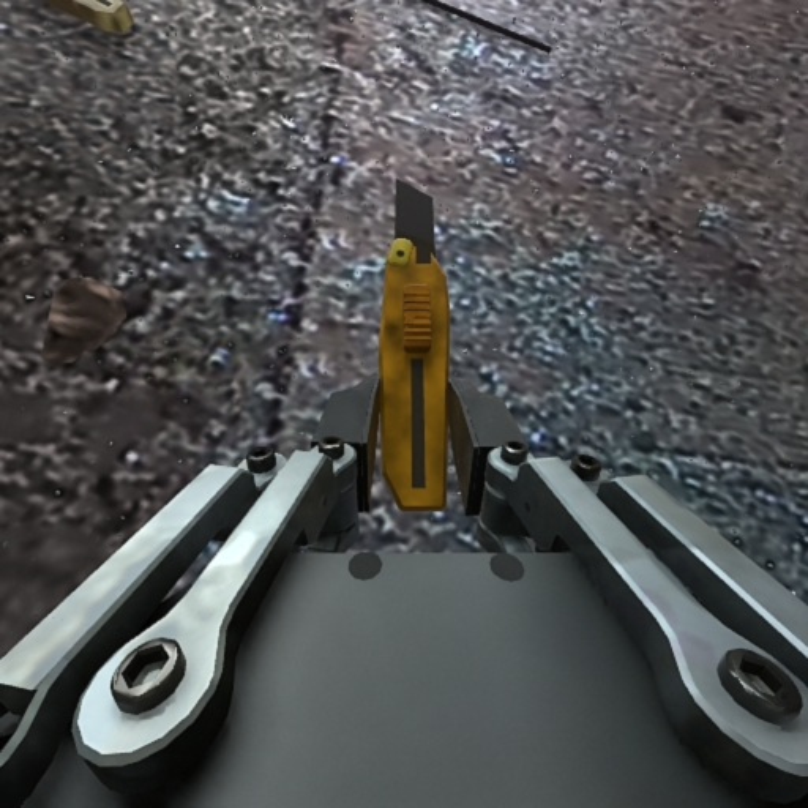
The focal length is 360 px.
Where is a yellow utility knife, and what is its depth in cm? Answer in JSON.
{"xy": [426, 294], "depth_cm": 13.1}
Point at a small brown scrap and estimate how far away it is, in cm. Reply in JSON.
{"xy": [76, 321], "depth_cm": 23.0}
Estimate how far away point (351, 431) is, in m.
0.085
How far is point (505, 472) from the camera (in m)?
0.070
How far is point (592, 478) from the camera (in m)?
0.068
